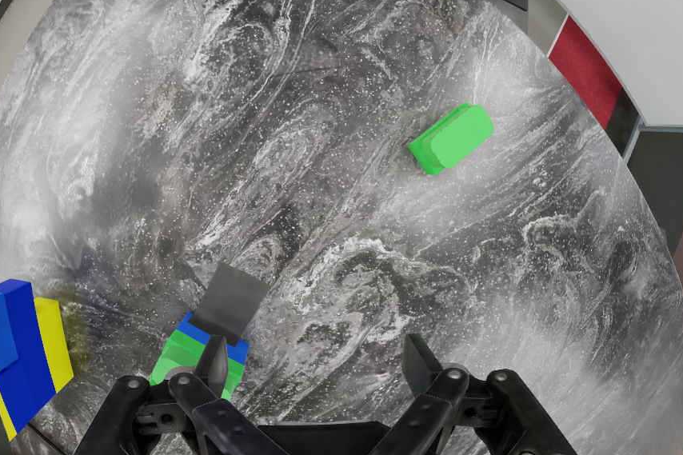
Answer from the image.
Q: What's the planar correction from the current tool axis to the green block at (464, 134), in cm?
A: Go 11.8 centimeters right and 11.6 centimeters up.
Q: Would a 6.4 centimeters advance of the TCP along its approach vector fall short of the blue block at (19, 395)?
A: No.
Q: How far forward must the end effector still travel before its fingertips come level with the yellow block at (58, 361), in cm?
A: About 9.8 centimeters along the axis.
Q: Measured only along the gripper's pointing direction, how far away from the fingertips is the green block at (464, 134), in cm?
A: 8.5 centimeters forward.
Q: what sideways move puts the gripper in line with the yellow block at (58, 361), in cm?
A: 26.3 centimeters left, more or less.
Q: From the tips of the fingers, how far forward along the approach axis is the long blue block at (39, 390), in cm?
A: About 5.5 centimeters along the axis.
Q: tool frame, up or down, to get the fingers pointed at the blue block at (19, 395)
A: You'd move down.
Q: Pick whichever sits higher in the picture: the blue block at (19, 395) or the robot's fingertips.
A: The robot's fingertips are higher in the picture.
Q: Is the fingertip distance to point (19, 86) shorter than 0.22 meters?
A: No.
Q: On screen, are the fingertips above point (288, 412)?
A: Yes.
